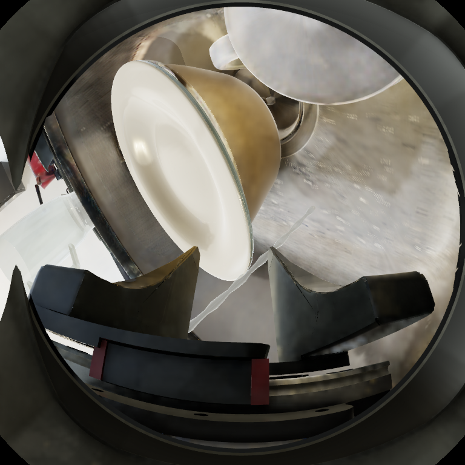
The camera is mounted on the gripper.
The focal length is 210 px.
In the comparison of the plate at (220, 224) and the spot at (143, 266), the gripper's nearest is the plate at (220, 224).
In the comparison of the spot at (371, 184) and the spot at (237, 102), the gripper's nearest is the spot at (237, 102).
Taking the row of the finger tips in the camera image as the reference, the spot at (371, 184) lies above it.
